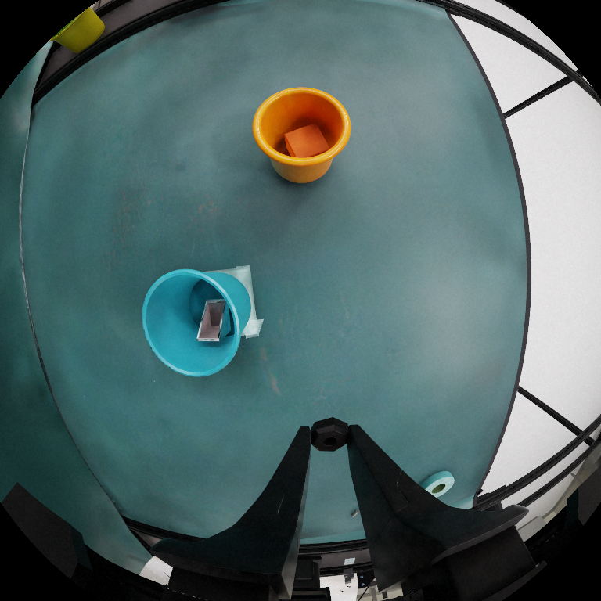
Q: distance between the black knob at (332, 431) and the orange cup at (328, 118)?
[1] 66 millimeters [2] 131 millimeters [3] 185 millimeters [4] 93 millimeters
[3]
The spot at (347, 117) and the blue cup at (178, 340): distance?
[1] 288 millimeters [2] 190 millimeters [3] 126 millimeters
[2]
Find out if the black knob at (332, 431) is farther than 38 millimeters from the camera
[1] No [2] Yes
[2]
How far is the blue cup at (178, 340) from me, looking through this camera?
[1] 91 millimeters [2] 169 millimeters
[2]
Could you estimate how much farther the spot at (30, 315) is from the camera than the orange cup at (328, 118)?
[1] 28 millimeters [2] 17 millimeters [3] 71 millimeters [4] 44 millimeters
[3]
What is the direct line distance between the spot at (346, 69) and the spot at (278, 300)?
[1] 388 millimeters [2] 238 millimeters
[2]
